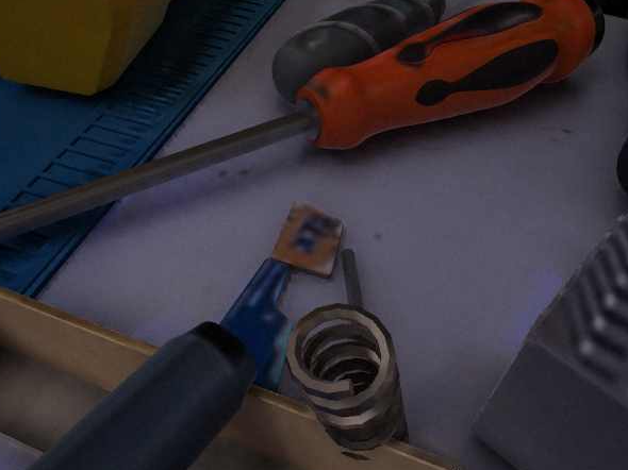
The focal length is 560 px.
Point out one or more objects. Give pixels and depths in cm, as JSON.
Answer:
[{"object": "large orange screwdriver", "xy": [500, 70], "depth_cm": 17.3}]

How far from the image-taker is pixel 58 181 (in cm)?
15.4

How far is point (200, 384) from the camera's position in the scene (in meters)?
0.079

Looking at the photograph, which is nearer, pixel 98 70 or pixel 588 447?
pixel 588 447

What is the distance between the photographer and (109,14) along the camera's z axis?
0.150 m

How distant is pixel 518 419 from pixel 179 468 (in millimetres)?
60

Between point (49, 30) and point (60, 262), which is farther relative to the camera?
point (49, 30)

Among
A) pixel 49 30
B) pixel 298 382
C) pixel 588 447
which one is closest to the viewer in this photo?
pixel 298 382

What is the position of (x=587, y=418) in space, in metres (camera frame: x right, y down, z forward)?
(0.042, 0.028, 0.086)

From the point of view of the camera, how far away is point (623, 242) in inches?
3.79

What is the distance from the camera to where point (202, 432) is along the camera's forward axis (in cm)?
7.8

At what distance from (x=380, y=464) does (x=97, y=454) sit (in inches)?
1.80

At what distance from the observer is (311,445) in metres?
0.098

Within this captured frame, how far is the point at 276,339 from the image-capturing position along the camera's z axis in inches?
4.98

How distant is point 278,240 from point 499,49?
0.092 metres

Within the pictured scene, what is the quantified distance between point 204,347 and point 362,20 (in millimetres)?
141

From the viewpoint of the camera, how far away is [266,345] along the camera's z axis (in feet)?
0.411

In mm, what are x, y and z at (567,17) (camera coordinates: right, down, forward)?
(84, -72, 184)
